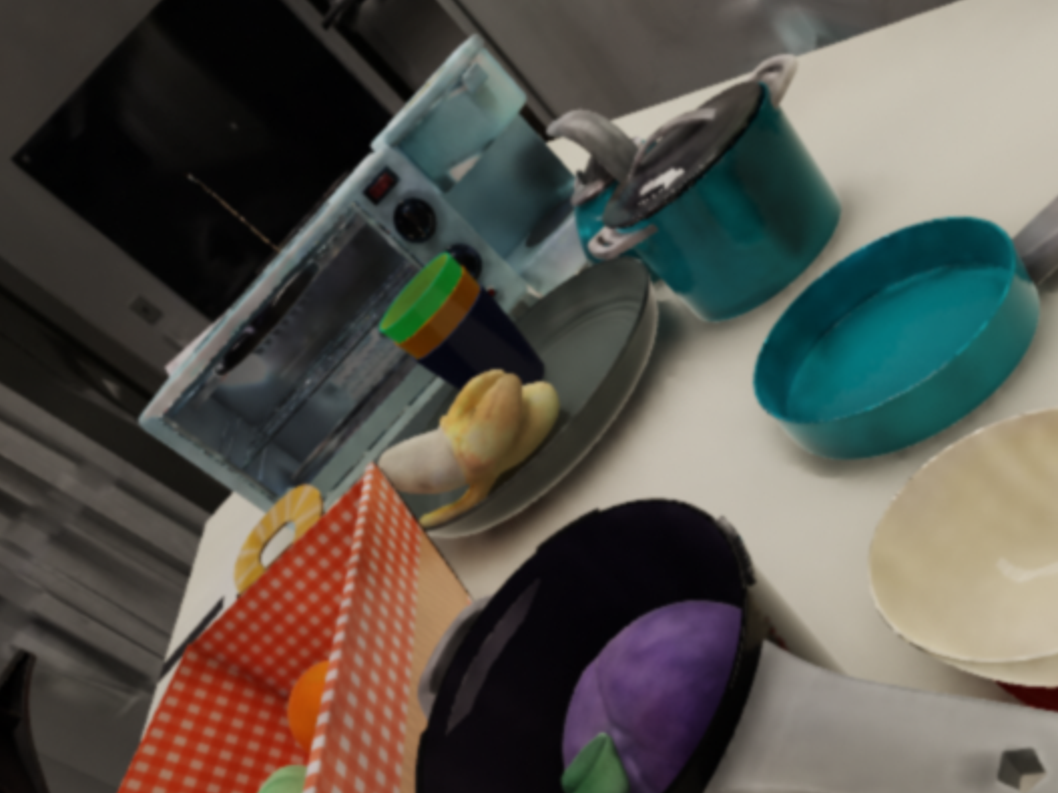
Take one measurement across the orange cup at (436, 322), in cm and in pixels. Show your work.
Actual size ~ 7.4 cm
Opposite edges: (409, 354), (475, 279)
Size in the image = sqrt((475 - 409)**2 + (354 - 279)**2) = 100 px
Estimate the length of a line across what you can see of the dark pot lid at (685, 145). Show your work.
Actual size ~ 11.2 cm
Opposite edges: (605, 226), (751, 80)
Size in the image = sqrt((751 - 605)**2 + (226 - 80)**2) = 206 px
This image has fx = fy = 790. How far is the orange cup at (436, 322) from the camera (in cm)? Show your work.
Depth = focal length * actual size / size in the image = 790 * 7.4 / 100 = 58.5 cm
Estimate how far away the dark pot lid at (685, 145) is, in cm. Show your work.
Depth = focal length * actual size / size in the image = 790 * 11.2 / 206 = 43.0 cm
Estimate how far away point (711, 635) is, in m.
0.21
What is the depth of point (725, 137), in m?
0.41
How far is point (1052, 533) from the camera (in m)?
0.23
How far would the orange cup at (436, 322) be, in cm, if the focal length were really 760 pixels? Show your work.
Depth = focal length * actual size / size in the image = 760 * 7.4 / 100 = 56.2 cm
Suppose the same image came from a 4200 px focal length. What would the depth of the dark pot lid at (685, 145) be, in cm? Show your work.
Depth = focal length * actual size / size in the image = 4200 * 11.2 / 206 = 228.3 cm
